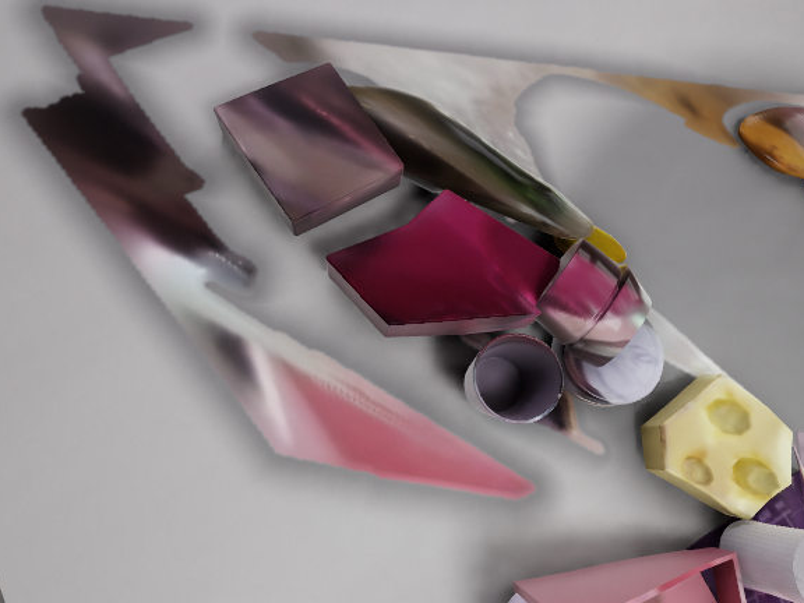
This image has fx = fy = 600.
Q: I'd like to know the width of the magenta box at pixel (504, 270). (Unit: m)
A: Just about 0.078 m.
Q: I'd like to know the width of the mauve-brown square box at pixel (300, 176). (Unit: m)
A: Just about 0.060 m.
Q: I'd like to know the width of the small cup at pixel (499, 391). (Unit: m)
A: Just about 0.038 m.
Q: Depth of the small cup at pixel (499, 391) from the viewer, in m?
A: Depth: 0.275 m.
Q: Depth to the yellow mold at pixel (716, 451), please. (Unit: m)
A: Estimated at 0.270 m.
